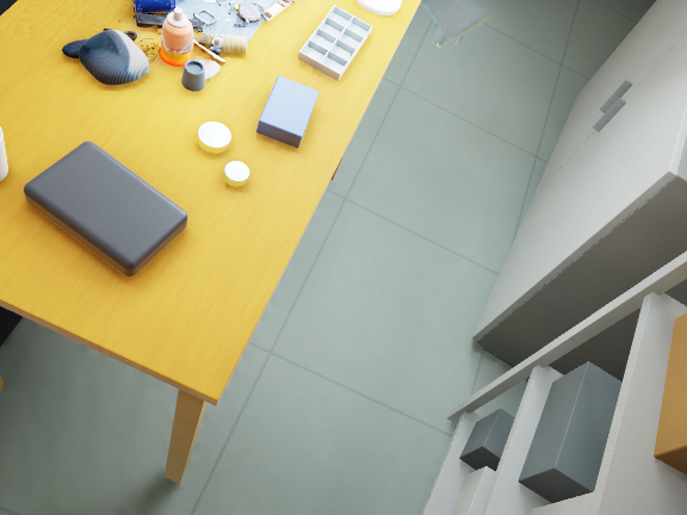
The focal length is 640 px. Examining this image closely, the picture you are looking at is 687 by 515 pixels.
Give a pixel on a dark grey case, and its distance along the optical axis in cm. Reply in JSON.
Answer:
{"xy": [74, 202], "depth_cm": 95.8}

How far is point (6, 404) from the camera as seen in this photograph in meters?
1.69

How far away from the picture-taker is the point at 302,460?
5.913 feet

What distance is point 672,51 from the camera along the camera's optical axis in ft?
5.76

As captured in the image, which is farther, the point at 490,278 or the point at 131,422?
the point at 490,278

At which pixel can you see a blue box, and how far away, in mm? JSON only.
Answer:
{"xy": [284, 99], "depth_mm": 1168}

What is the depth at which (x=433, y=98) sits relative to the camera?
2.62 metres

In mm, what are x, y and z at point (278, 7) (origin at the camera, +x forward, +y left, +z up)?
(1317, 130, 506)

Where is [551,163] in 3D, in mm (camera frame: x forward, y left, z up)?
(2479, -818, 368)

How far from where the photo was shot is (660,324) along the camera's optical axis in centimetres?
113.5

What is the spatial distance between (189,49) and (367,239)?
1.15 meters

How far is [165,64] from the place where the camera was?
3.865 ft

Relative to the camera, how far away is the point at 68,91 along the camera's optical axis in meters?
1.10

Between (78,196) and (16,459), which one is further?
(16,459)

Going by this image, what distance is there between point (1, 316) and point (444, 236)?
138.7 centimetres

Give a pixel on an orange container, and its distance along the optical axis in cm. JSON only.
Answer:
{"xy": [183, 45], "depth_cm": 114.5}

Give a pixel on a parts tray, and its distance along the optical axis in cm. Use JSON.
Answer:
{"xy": [352, 31], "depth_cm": 132.3}

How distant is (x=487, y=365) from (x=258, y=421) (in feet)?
2.53

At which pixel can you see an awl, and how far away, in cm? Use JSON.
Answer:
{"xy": [235, 42], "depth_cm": 121.2}

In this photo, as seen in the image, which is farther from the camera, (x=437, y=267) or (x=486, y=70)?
(x=486, y=70)

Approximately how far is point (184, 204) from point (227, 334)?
0.23 meters

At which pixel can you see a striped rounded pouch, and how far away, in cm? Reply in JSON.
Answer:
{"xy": [98, 54], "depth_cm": 110.1}

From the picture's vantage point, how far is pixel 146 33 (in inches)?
47.25
